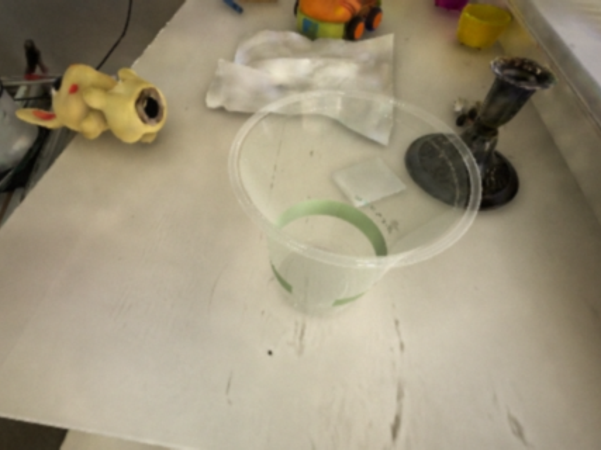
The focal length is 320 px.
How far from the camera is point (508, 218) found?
262mm

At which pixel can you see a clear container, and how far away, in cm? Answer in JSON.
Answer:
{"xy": [358, 189], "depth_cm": 18.5}

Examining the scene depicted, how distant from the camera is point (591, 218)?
0.27 metres

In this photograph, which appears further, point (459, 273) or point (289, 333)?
point (459, 273)

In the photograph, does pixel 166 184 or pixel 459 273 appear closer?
pixel 459 273

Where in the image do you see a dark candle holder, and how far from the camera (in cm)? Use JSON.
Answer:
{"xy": [498, 100], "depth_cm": 22.8}

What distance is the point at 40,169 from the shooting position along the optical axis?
494mm

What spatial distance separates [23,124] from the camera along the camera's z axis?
47.1 centimetres

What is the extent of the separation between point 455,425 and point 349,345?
64mm

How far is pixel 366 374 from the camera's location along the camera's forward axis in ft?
0.60

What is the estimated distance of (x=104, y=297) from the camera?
194 millimetres

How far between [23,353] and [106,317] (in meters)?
0.04

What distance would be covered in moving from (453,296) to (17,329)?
26.8 cm

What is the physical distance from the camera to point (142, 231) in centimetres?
22.4

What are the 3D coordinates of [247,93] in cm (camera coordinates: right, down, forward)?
(-5.5, -13.2, 32.0)

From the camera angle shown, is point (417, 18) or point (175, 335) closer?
point (175, 335)

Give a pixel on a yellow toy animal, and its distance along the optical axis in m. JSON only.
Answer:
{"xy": [131, 100], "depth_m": 0.234}

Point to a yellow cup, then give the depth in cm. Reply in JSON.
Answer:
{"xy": [486, 27], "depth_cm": 40.2}

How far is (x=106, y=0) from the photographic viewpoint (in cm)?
103.4

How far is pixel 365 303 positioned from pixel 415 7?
49.9 centimetres

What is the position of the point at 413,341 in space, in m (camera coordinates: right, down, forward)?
(0.067, 0.069, 0.197)
